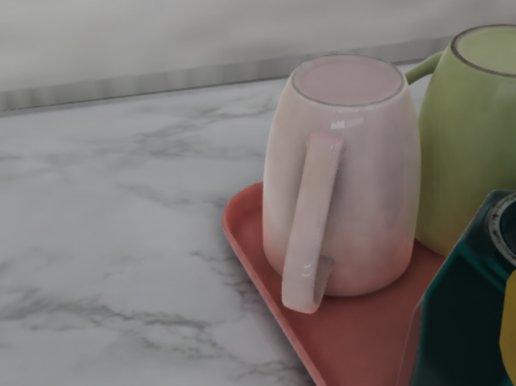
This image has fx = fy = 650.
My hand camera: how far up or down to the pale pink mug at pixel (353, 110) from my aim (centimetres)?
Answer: up: 0.6 cm
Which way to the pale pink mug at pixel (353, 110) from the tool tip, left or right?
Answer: right
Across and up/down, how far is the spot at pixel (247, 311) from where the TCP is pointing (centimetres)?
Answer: right: 2.6 cm; down: 10.0 cm
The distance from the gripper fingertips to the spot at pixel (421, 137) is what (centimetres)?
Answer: 26.7 cm
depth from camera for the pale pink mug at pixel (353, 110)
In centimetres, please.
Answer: 27.8 cm
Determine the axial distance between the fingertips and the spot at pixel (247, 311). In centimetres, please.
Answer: 21.7 cm
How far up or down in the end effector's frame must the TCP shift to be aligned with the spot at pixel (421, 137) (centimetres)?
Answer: down: 1.4 cm
